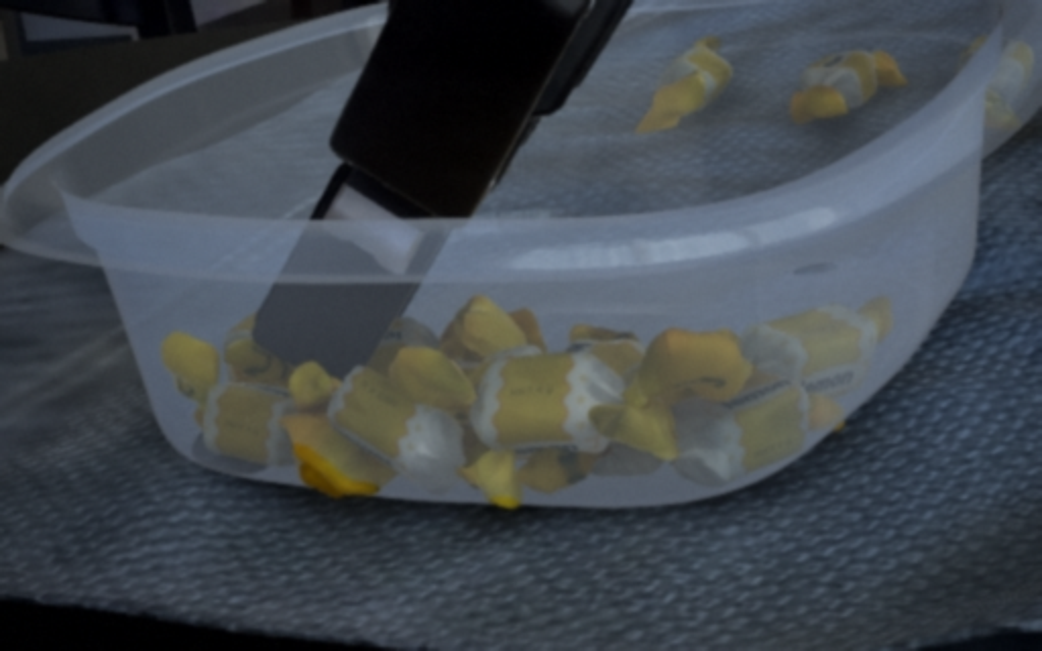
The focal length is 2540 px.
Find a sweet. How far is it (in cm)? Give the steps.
Pixel: (351, 487)
Edges: (295, 452), (368, 494)
Span in pixels = sqrt((368 - 295)^2 + (494 - 452)^2) = 84 px
Physical span: about 1.5 cm
Distance from the camera = focal length * physical span / span in pixels = 2540 * 1.5 / 84 = 45.4 cm
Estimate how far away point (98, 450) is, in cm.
47.5
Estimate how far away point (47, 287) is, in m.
0.581
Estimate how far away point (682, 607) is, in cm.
38.1
